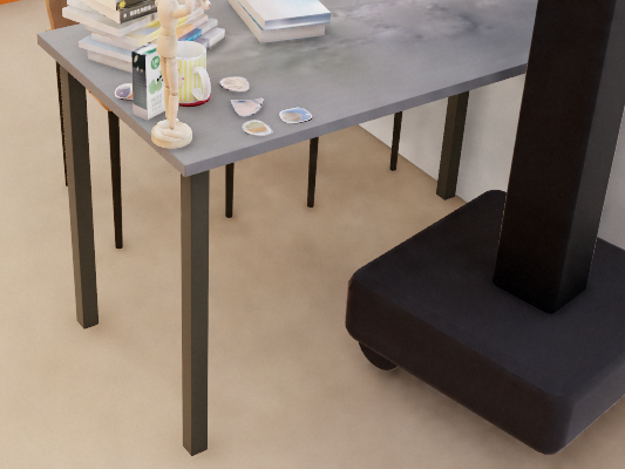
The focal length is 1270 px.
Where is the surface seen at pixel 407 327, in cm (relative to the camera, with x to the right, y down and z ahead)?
(20.6, 20.2, 274.0)

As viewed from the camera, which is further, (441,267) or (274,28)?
(441,267)

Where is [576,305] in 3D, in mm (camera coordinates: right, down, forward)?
(577, 155, 2766)

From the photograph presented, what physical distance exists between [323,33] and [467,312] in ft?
2.211

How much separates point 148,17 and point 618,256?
121.4 cm

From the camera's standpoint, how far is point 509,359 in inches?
102.55

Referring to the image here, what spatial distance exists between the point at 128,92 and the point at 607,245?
1.211 meters

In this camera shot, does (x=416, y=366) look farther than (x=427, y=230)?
No

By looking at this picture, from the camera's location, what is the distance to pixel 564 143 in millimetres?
2524

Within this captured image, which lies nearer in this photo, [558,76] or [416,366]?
[558,76]

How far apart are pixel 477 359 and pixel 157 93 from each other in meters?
0.865

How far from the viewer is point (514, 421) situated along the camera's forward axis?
2.622m

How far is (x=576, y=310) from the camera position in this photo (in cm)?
275.2

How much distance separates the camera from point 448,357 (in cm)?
268.5

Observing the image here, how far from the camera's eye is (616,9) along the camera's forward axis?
2.344 metres

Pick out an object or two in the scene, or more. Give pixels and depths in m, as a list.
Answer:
- chair (116, 153): 3.146 m
- book (123, 18): 2.441 m

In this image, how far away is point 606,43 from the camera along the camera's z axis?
2377mm

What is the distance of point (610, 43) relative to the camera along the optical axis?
238.6 centimetres
